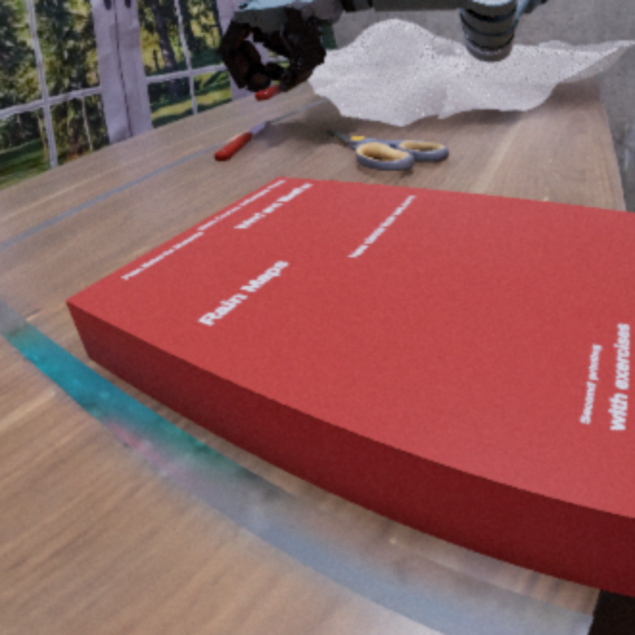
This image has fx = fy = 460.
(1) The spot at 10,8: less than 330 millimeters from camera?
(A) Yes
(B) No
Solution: (B) No
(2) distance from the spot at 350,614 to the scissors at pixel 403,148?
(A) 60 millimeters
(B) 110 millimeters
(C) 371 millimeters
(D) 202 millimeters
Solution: (C) 371 millimeters
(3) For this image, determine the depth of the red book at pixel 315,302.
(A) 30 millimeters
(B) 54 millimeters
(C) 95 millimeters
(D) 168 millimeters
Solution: (D) 168 millimeters
